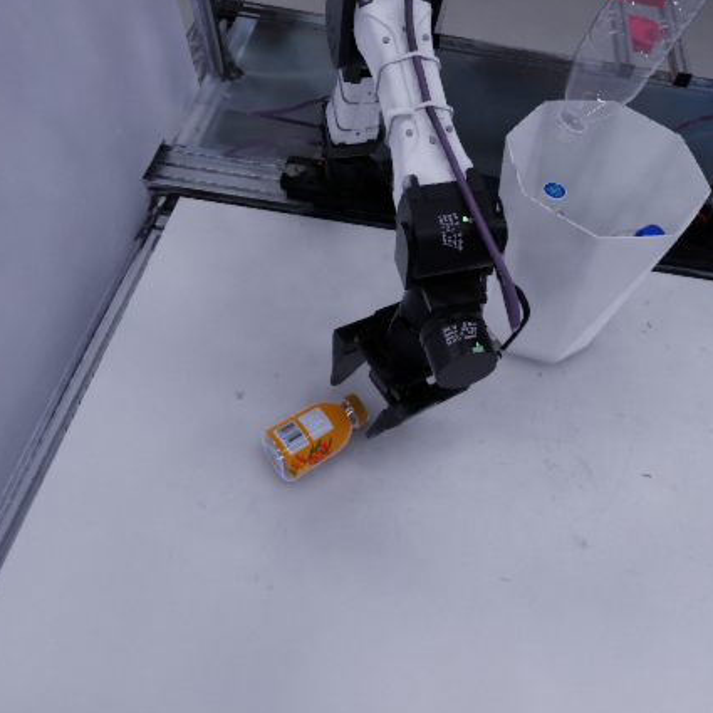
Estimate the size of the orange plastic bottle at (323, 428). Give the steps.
True size ≈ 11.8 cm
Edge pixels: (270, 460), (357, 408)
Apparent size = √((357 - 270)² + (460 - 408)²) = 101 px
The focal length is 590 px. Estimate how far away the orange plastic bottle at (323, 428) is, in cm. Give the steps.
Distance from the camera = focal length × true size / apparent size = 590 × 11.8 / 101 = 68.9 cm
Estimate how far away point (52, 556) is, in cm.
62.2
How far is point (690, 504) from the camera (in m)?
0.74
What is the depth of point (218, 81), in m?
1.07
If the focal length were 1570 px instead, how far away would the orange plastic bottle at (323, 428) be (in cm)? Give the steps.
Distance from the camera = focal length × true size / apparent size = 1570 × 11.8 / 101 = 183.4 cm
